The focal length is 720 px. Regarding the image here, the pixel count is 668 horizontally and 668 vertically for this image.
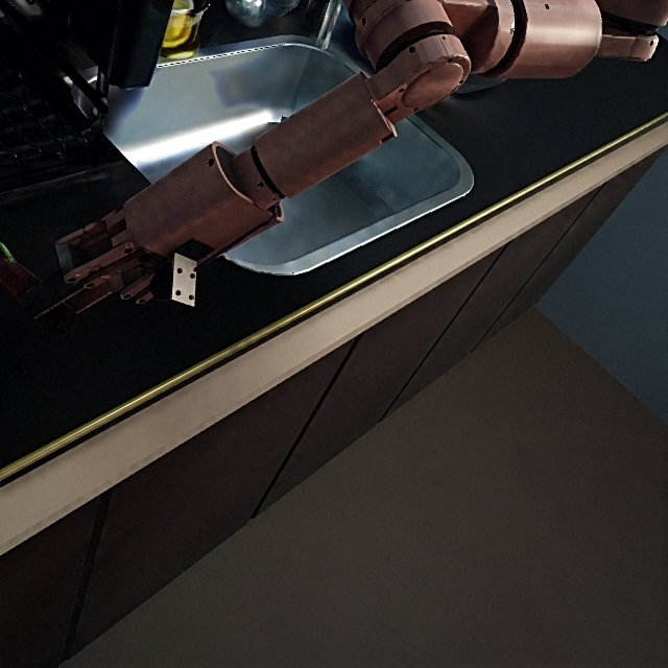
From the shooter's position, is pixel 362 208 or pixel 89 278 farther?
pixel 362 208

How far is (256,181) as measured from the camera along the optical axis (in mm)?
484

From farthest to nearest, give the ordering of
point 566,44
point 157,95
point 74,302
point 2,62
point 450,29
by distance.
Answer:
1. point 157,95
2. point 2,62
3. point 74,302
4. point 566,44
5. point 450,29

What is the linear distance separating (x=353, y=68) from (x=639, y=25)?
665mm

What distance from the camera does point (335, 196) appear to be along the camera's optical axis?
1.211 meters

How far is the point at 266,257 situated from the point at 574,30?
1.992 feet

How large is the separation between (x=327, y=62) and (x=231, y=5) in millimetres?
178

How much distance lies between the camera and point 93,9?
0.734m

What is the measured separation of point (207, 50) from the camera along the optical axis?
1067mm

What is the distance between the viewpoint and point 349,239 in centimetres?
90.2

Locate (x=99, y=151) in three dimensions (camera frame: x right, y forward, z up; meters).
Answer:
(-0.263, 0.807, 0.205)

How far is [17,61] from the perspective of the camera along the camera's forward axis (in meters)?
0.856

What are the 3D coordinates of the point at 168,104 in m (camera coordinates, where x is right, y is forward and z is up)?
(-0.245, 1.062, 0.339)

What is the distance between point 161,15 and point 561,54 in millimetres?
401

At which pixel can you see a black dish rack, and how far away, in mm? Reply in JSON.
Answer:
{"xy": [24, 165], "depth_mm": 745}

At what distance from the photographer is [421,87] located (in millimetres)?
453

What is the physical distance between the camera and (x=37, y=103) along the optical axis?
0.838 meters
